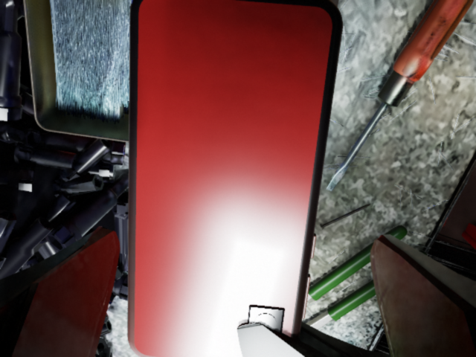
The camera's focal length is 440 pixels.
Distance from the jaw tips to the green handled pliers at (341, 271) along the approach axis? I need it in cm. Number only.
10.3

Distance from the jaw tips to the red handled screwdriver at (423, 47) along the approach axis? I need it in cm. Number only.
16.3

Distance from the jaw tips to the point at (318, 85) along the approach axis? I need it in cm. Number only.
5.6

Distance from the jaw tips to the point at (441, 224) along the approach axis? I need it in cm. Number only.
12.7

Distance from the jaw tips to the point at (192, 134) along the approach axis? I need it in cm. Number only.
4.7

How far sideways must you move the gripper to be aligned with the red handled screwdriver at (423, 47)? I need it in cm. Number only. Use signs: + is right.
11.2

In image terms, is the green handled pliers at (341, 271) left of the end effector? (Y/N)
N

